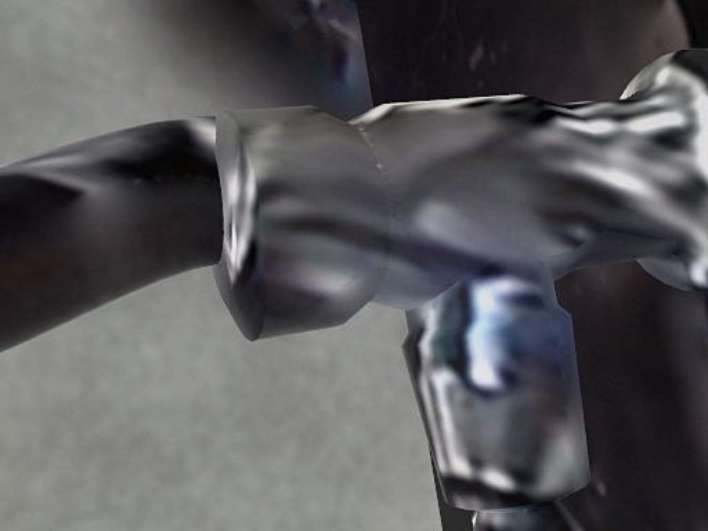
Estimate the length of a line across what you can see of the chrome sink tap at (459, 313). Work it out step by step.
Actual span ≈ 5.6 cm
Opposite edges: (459, 98), (459, 507)
Span in the image = 507 - 98 = 409 px
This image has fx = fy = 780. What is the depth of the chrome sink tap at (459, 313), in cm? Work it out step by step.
Depth = focal length × actual span / span in the image = 780 × 5.6 / 409 = 10.7 cm
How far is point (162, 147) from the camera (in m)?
0.098
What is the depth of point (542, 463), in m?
0.103
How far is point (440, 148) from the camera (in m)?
0.101
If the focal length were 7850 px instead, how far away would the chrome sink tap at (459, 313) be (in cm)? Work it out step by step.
Depth = focal length × actual span / span in the image = 7850 × 5.6 / 409 = 107.5 cm
